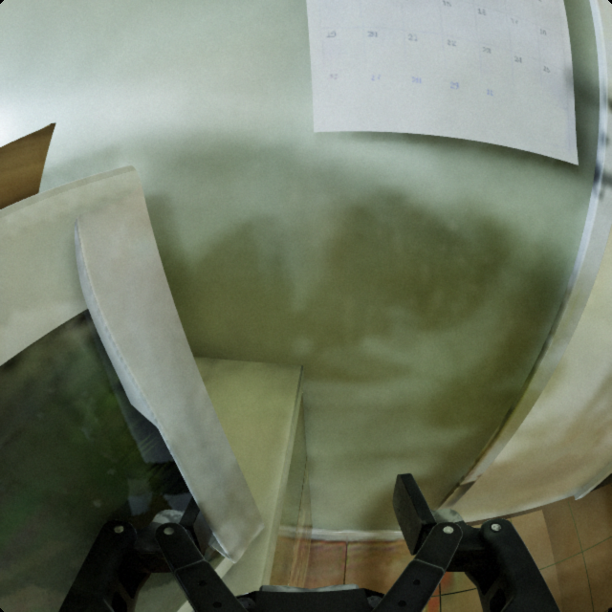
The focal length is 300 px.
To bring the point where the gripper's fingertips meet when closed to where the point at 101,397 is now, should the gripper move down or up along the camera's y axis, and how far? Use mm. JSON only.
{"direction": "up", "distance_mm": 60}

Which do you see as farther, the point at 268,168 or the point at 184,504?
the point at 268,168

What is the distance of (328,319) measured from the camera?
0.387 meters

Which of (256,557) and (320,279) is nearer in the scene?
(256,557)

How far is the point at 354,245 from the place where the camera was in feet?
1.080

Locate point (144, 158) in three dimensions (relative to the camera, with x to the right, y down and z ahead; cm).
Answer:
(-19.7, -18.1, 29.4)

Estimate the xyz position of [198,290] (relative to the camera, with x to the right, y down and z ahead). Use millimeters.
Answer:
(-147, -22, 387)

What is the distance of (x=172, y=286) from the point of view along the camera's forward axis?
1.276 ft

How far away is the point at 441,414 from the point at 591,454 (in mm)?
807

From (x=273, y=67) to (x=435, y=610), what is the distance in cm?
144.6

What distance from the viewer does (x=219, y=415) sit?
1.166ft

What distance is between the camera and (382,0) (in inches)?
6.61

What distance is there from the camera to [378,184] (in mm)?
289

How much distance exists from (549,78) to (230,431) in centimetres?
55.9

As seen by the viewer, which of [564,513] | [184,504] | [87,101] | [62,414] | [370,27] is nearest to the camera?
[62,414]

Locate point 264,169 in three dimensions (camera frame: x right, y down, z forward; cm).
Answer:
(-4.5, -14.7, 29.4)

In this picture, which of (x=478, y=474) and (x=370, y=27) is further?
(x=478, y=474)

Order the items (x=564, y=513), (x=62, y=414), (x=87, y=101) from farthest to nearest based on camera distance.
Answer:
(x=564, y=513) → (x=87, y=101) → (x=62, y=414)

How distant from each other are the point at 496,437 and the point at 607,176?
1.676ft

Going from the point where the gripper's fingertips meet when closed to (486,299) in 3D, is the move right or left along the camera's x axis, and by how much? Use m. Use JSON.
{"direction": "right", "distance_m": 0.237}

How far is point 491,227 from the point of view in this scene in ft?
0.957

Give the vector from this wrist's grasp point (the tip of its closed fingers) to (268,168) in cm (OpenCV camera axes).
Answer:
(-4.2, -23.6, 15.7)

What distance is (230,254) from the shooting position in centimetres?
35.3

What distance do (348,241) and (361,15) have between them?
0.819ft

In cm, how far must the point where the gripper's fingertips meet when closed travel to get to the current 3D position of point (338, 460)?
51.1

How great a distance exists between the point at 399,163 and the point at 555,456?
3.023 ft

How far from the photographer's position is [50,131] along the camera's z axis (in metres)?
0.170
